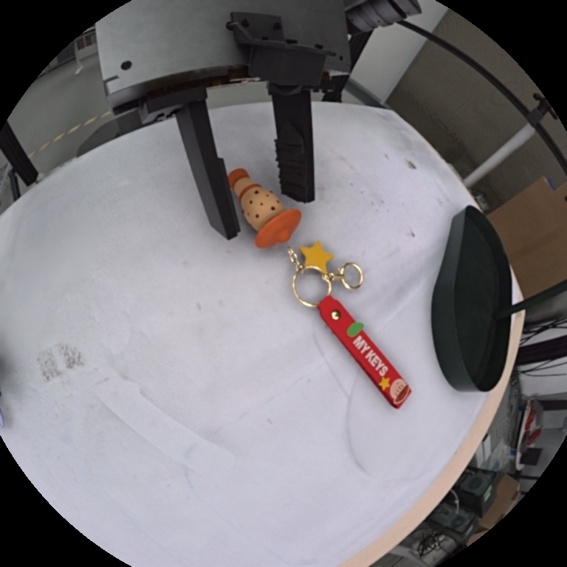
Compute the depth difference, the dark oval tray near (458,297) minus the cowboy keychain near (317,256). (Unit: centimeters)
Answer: 4.4 cm
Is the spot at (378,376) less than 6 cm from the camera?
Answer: No
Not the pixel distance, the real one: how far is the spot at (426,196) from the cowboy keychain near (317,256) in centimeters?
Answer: 22.6 cm
